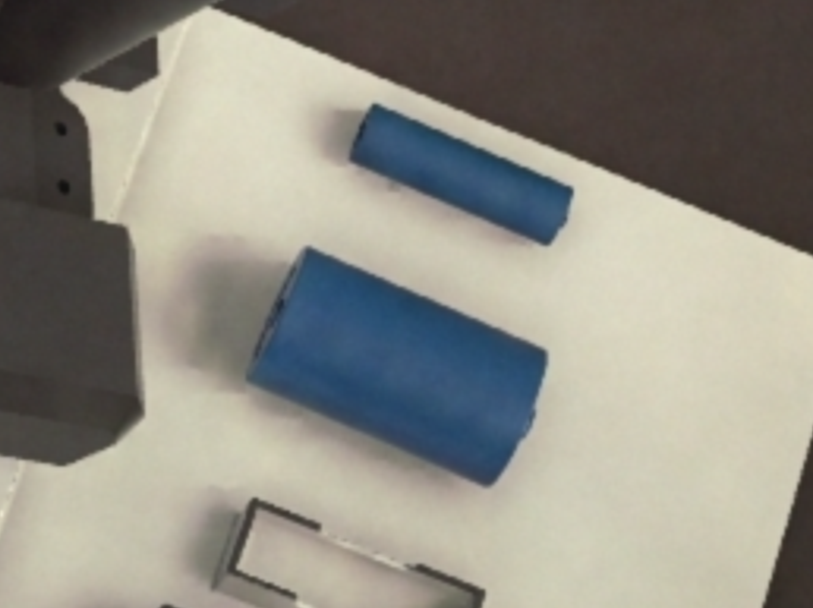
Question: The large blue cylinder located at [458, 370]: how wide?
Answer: ~33 mm

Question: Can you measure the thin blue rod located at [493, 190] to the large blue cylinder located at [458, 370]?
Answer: ~55 mm

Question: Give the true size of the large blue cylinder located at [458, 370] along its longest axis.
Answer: ~61 mm

